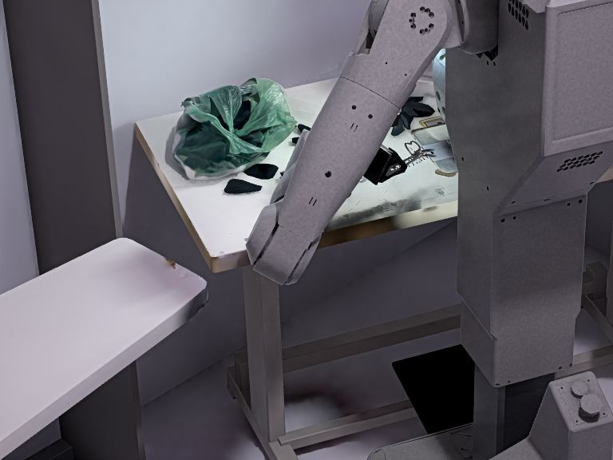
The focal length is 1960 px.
camera-to-green plastic bag @ 266,118 distance: 3.9 m
the spot at pixel 588,446 camera range: 3.4 m
the spot at pixel 511,101 distance from lens: 3.2 m
